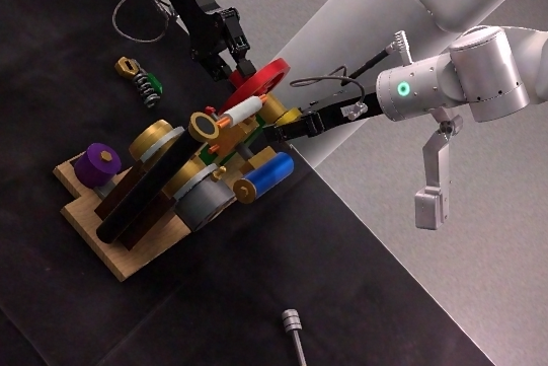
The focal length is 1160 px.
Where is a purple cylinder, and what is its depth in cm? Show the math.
Position in the image: (103, 162)
Endpoints: (86, 186), (114, 151)
Size in pixels = sqrt((114 - 86)**2 + (186 - 151)**2) = 45 px
Real size ~ 4.8 cm
Distance = focal length * real size / size in pixels = 1160 * 4.8 / 45 = 123.7 cm
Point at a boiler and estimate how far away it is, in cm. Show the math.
Position in the image: (196, 217)
Endpoints: (182, 220), (225, 183)
Size in pixels = sqrt((225 - 182)**2 + (220 - 183)**2) = 57 px
Real size ~ 5.8 cm
Distance = focal length * real size / size in pixels = 1160 * 5.8 / 57 = 118.0 cm
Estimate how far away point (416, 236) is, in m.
2.934
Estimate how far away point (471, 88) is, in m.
1.158
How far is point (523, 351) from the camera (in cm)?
289.9
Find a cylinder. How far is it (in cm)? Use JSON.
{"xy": [261, 172], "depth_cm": 123.1}
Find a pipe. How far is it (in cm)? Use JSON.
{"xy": [247, 118], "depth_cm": 123.1}
